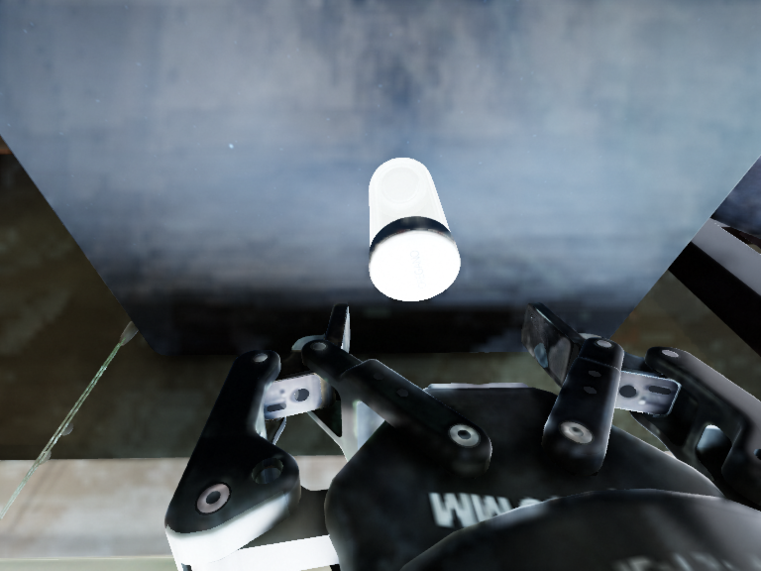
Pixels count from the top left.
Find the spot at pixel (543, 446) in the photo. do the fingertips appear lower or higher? higher
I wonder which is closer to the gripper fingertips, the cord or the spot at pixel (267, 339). the spot at pixel (267, 339)
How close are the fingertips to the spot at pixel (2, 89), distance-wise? about 261 millimeters
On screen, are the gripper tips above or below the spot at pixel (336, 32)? below
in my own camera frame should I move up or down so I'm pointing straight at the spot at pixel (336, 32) up
